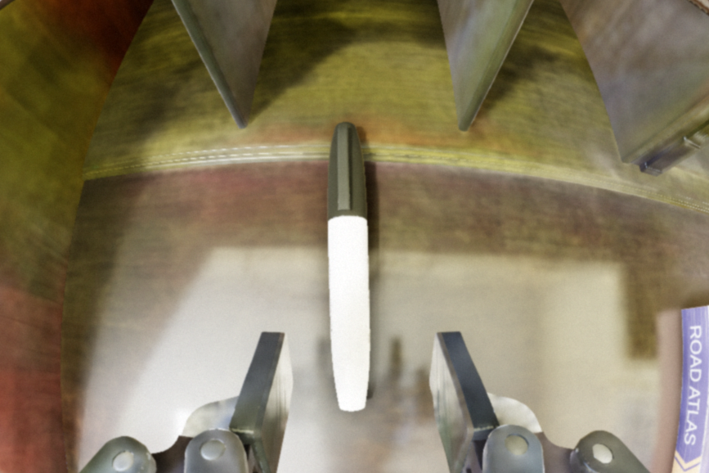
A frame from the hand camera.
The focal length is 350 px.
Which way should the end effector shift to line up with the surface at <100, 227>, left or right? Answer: left
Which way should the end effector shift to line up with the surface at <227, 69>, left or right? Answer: left
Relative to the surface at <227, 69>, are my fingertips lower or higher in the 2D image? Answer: lower
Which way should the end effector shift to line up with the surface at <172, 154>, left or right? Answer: left
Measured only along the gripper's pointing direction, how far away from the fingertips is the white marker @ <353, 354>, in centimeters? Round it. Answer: 3 centimeters
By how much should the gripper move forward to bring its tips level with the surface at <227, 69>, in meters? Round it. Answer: 0.09 meters
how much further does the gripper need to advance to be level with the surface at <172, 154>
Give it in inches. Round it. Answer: 4 inches
